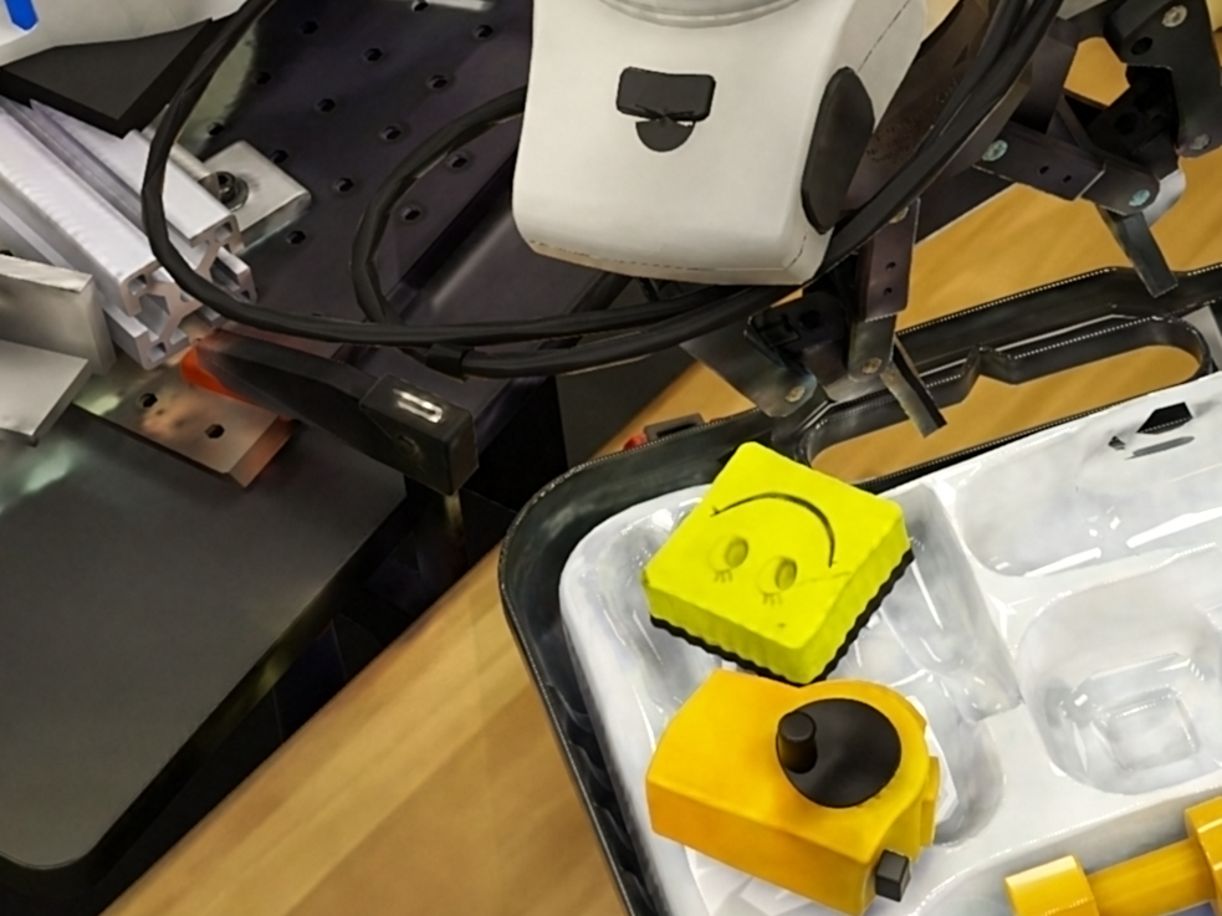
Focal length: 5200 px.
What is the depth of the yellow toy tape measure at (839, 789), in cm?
124.5
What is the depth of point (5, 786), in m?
1.50
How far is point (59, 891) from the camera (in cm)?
149.0
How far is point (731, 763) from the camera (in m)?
1.24
